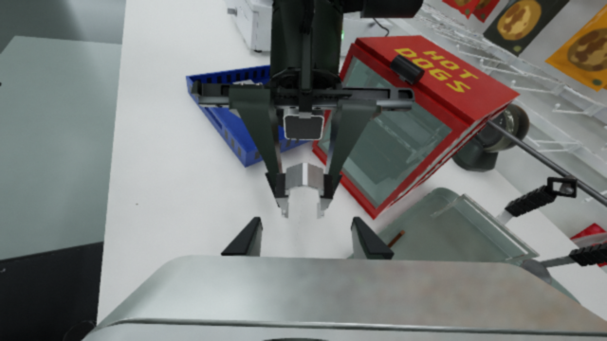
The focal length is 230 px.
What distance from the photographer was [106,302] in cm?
21.1

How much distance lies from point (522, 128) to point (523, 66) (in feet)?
1.850

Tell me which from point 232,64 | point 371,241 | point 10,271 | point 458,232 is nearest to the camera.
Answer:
point 371,241

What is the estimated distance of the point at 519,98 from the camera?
2.686ft

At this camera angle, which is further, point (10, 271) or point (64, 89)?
point (64, 89)

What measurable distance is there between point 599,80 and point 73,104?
2.124 metres

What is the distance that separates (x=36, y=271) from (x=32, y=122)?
994 millimetres

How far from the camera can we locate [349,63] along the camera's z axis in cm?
27.7

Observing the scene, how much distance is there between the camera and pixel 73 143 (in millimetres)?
1117

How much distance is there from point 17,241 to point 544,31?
1.955 m

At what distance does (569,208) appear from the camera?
29.48 inches

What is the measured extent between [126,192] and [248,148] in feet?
0.551

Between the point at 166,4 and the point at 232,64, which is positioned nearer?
the point at 232,64

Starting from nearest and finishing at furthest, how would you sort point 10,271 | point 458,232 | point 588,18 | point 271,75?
point 271,75 < point 458,232 < point 10,271 < point 588,18

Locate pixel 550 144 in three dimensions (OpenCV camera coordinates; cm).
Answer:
(83.3, -8.8, 76.5)

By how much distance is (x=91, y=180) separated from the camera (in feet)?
3.363

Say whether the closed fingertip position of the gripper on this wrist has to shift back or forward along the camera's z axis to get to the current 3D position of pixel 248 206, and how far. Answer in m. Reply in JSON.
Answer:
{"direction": "forward", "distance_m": 0.180}

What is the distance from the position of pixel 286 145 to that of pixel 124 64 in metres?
0.355

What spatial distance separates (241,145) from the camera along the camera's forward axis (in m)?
0.327

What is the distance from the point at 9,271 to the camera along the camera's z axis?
575 millimetres

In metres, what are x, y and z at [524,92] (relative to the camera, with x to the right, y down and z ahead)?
(0.782, -0.278, 0.804)

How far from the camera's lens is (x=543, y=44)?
0.743m

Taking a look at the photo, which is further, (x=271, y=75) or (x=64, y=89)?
(x=64, y=89)

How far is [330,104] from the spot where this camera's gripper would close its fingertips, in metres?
0.102

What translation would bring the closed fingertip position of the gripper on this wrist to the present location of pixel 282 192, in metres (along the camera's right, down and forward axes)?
(-0.014, -0.019, 0.004)

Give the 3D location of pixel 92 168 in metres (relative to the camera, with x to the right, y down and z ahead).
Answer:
(-0.988, -0.011, 1.062)

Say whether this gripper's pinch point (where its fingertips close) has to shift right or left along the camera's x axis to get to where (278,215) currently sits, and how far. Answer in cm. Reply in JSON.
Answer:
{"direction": "left", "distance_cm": 3.6}
